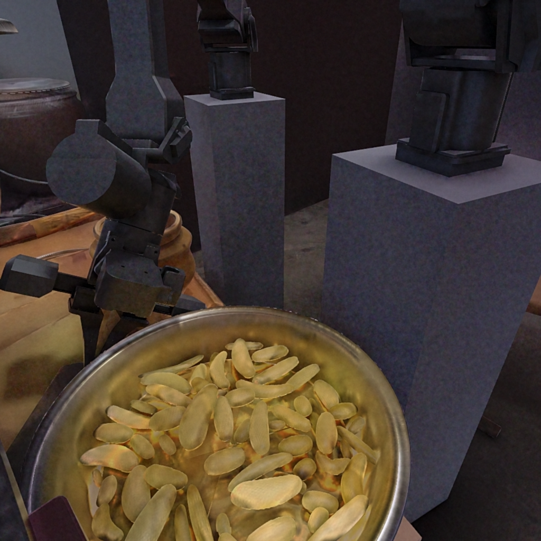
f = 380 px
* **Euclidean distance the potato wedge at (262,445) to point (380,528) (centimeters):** 9
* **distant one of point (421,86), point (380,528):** point (421,86)
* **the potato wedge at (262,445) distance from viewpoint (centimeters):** 26
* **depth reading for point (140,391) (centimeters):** 35
